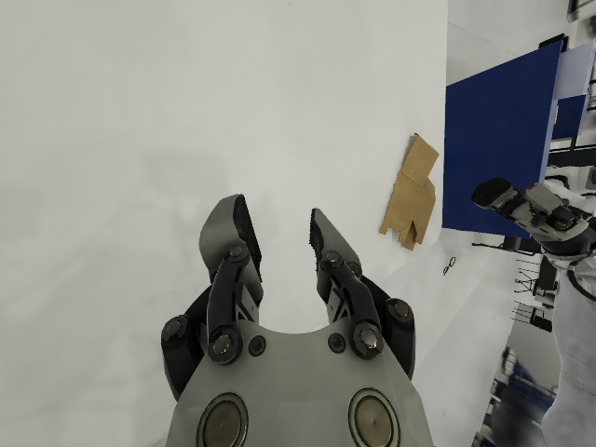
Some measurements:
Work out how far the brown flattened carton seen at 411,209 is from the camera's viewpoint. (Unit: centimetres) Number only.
40

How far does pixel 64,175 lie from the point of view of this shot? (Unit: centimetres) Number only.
14

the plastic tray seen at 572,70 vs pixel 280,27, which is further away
plastic tray seen at 572,70

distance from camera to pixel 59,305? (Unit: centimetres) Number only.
15

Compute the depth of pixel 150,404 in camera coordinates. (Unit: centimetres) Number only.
19

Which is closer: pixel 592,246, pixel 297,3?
pixel 297,3

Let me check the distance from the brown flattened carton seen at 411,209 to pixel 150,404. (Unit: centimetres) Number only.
50

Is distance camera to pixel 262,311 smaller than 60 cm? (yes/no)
yes

